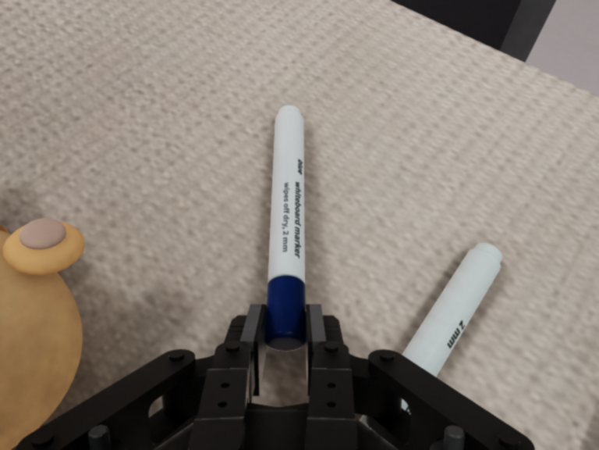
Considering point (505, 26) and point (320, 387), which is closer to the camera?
point (320, 387)

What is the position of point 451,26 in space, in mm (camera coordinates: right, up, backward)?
(152, 197, -484)

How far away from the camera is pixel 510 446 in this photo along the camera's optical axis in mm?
119

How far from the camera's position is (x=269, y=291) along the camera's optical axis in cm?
21.3

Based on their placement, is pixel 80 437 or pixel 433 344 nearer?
pixel 80 437

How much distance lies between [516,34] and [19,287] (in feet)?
1.61

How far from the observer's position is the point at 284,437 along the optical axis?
0.411 feet

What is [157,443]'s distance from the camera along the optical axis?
15.0 cm

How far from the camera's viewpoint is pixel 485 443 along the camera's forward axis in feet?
0.40

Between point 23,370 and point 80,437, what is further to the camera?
point 23,370

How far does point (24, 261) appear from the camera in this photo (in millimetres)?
173

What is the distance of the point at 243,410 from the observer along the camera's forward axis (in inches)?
4.98

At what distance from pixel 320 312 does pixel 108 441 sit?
9.6 centimetres

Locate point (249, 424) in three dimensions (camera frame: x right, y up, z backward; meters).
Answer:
(-0.013, -0.053, -0.130)

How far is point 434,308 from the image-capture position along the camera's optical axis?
22.2 cm

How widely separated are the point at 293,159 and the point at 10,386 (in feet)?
0.52

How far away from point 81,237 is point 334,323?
0.346 feet

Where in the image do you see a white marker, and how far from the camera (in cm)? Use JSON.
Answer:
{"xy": [473, 279], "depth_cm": 22.5}
